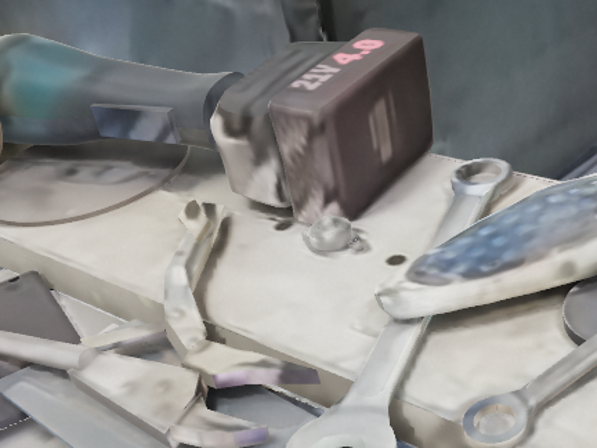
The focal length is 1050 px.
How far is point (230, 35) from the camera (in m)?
1.706
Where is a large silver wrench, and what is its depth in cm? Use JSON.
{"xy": [376, 390], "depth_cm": 47.5}
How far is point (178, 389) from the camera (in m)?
0.498
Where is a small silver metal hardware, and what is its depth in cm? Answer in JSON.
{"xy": [325, 234], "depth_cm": 59.4}
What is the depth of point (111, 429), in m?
0.510
